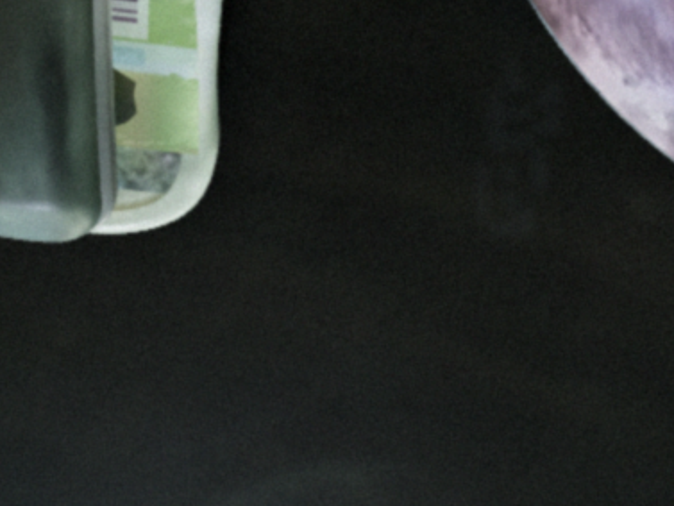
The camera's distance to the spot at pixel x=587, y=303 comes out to 238 millimetres.
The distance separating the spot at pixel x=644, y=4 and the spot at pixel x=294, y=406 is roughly 110 millimetres.
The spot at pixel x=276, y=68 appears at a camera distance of 223 millimetres.
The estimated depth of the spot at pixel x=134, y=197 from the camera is 204 millimetres.
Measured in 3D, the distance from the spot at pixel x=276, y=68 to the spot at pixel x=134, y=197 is 35 millimetres.
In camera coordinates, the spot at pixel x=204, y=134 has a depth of 199 millimetres.
